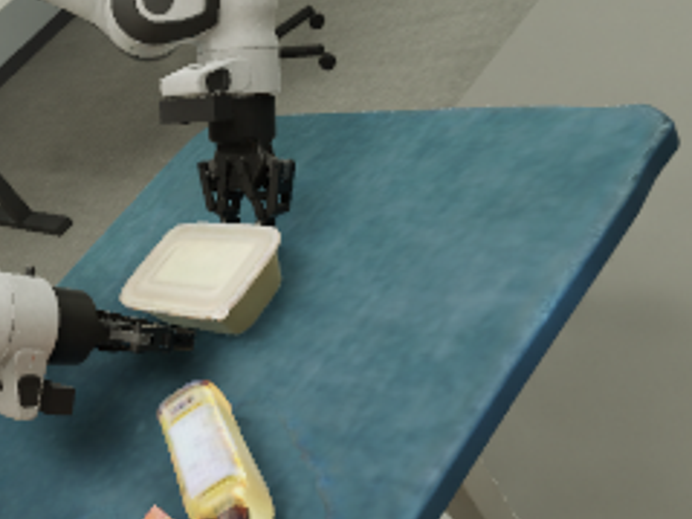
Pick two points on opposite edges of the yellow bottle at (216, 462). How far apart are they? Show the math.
Physical size ≈ 6.2 cm
Endpoints: (176, 480), (246, 449)
Size in pixels = √((246 - 176)² + (480 - 449)²) = 77 px
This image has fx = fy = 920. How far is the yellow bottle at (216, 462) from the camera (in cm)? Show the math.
Distance = focal length · physical size / size in pixels = 920 · 6.2 / 77 = 74.1 cm
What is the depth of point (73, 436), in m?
0.98
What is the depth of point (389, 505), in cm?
69.5
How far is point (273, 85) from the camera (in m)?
0.97
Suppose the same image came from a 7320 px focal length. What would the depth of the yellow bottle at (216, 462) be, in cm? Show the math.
Distance = focal length · physical size / size in pixels = 7320 · 6.2 / 77 = 589.4 cm
